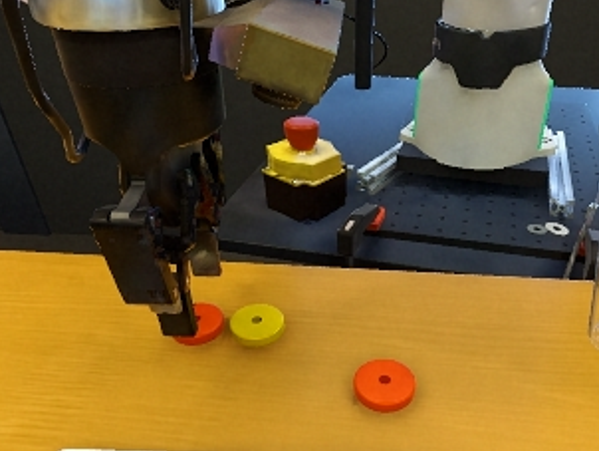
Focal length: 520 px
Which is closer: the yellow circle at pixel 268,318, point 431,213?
The yellow circle at pixel 268,318, I think.
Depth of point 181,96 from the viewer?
The camera is 10.4 inches from point 181,96.
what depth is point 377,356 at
It's about 13.3 inches away.
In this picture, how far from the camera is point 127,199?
Point 127,199 sits about 10.6 inches away.
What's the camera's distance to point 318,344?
13.9 inches or so.
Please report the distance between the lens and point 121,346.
Close to 14.3 inches.
